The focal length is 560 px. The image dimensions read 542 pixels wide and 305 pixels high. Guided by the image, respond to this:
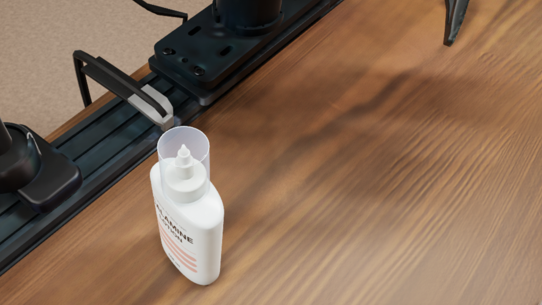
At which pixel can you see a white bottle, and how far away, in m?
[183, 233], 0.364 m

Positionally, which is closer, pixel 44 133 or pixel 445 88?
pixel 445 88

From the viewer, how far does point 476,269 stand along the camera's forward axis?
44.8 centimetres

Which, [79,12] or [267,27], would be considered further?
[79,12]

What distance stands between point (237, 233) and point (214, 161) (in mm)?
73

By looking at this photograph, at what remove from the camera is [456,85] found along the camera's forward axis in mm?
573

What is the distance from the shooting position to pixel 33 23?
1641mm

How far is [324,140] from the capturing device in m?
0.52

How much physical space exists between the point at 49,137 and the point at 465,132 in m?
0.38

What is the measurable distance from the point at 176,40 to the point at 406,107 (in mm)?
230

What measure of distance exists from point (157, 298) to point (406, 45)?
373mm

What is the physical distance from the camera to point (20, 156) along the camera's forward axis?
1.355 feet

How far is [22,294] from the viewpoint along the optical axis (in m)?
0.40

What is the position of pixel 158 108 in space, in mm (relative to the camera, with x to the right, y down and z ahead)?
(-94, -37, 469)

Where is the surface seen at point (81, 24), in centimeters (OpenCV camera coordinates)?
(-55.9, -37.7, 165.6)

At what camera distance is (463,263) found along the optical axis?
0.45 metres

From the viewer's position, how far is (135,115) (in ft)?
1.63

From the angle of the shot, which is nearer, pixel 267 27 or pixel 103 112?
pixel 103 112
